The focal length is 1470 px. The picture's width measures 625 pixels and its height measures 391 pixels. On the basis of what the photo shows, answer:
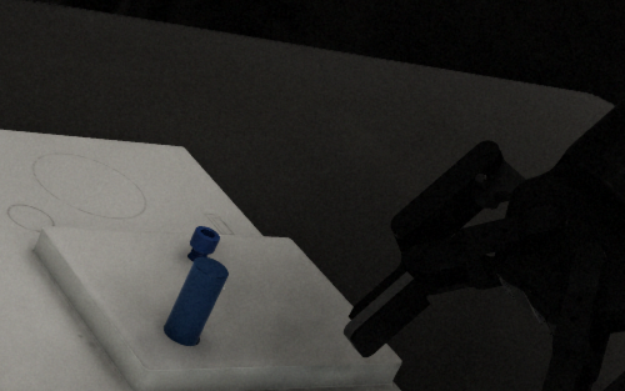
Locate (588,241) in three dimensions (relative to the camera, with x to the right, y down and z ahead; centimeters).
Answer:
(11.3, 1.9, 60.0)

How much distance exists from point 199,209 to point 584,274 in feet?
0.875

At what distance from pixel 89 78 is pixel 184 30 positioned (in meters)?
0.159

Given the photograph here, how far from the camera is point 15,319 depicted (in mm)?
623

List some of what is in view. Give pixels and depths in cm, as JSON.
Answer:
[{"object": "blue peg", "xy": [203, 271], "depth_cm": 62.1}, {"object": "small blue fastener", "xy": [206, 239], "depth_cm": 69.7}]

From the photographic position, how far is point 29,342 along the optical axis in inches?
24.10

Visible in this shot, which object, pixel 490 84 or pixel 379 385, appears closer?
pixel 379 385

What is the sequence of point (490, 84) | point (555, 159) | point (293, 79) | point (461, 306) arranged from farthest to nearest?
point (490, 84), point (555, 159), point (293, 79), point (461, 306)

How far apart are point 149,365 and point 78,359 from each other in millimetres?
32

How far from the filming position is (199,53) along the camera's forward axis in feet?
3.336

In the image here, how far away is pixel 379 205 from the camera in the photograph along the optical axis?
914 millimetres

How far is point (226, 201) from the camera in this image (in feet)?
2.663

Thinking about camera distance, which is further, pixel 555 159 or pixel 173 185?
pixel 555 159

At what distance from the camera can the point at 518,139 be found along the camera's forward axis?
3.762ft

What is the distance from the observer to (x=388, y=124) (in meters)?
1.051

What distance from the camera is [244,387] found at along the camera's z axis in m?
0.648

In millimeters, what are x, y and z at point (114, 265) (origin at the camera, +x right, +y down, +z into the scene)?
(-90, 32, 669)

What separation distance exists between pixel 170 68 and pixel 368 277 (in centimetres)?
23.6
